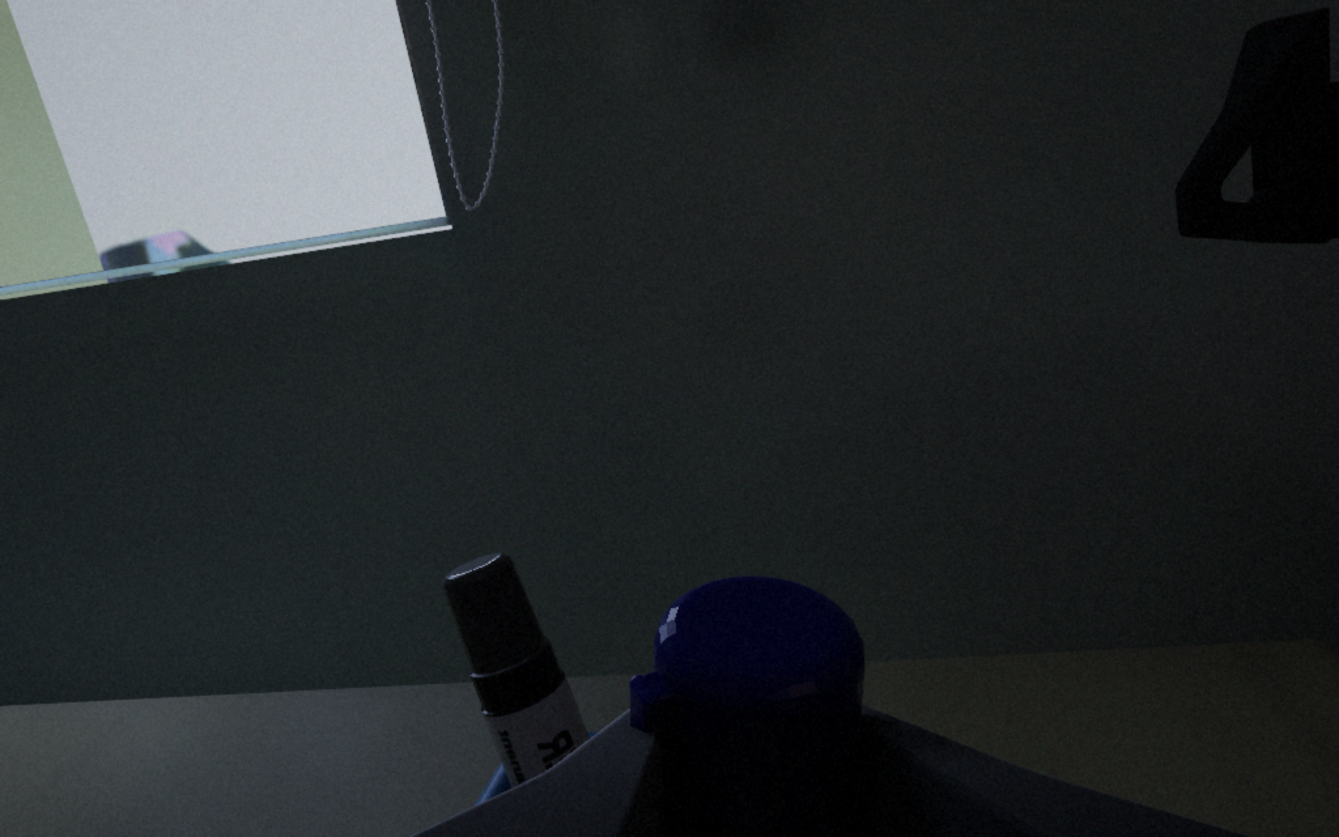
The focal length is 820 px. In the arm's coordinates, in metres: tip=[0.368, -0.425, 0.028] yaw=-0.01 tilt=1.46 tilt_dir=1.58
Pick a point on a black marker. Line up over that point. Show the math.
Black marker: pixel (526, 738)
Spot straight below the gripper: (751, 789)
Offset right in the image ≈ -0.038 m
Offset up in the image ≈ 0.045 m
Image right, in the arm's axes = (cos(yaw), sin(yaw)) = (cos(-0.01), sin(-0.01)) = (1.000, -0.010)
Image up, in the arm's axes = (-sin(yaw), cos(yaw)) = (0.010, 1.000)
Move = offset right × image right + offset up × image up = -0.038 × (1.000, -0.010) + 0.045 × (0.010, 1.000) = (-0.038, 0.045) m
Target = tip + move = (0.368, -0.425) + (-0.038, 0.045) = (0.330, -0.380) m
Length of the move = √((-0.038)² + 0.045²) = 0.059 m
Lined up before moving (within 0.02 m)? 0.059 ≥ 0.02, so no
